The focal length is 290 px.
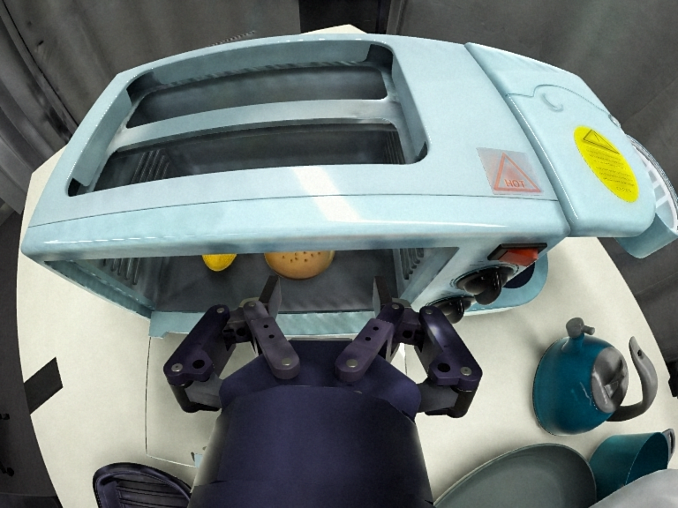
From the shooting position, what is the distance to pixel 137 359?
0.267 m

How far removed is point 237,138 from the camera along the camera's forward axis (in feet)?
0.872

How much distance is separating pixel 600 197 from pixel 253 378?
19.6 cm

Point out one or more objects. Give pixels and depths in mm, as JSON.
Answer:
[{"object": "teal kettle", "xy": [570, 390], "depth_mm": 206}]

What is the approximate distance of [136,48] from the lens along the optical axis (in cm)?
97.1

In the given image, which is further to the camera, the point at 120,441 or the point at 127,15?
the point at 127,15

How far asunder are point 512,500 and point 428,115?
0.376 m

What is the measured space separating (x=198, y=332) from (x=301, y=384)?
6.3 centimetres

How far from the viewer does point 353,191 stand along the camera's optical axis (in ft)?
0.373

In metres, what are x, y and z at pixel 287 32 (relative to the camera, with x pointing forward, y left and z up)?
(1.209, 0.271, 1.165)

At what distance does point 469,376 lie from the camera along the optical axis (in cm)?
10.5

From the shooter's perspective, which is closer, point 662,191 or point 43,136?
point 662,191

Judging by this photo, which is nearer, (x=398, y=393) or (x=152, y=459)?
(x=398, y=393)

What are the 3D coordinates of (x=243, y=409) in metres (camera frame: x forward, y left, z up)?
(0.072, 0.027, -0.044)

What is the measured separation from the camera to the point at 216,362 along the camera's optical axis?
137mm

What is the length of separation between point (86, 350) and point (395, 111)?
0.435 metres

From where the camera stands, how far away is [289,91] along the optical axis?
221 mm

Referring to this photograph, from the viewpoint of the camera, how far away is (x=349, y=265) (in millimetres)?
271
